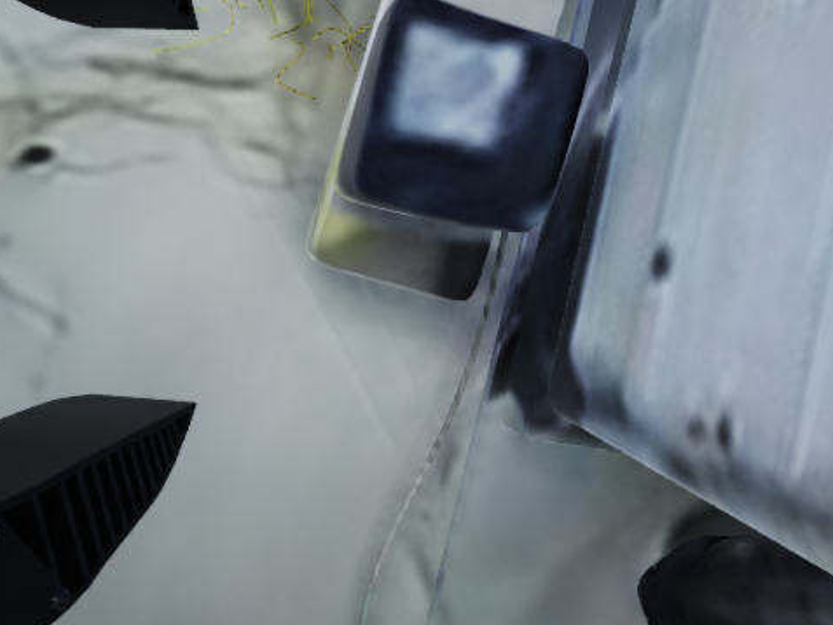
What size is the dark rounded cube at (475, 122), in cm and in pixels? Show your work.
Actual size ≈ 6.3 cm
Opposite edges: (360, 88), (567, 150)
Size in the image = √((567 - 360)² + (150 - 88)²) = 216 px
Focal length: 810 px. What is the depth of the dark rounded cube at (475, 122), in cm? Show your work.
Depth = focal length × actual size / size in the image = 810 × 6.3 / 216 = 23.6 cm
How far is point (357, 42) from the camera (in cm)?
28.5
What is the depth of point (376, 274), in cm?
26.7
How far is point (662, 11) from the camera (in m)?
0.27
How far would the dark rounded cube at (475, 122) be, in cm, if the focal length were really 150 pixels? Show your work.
Depth = focal length × actual size / size in the image = 150 × 6.3 / 216 = 4.4 cm
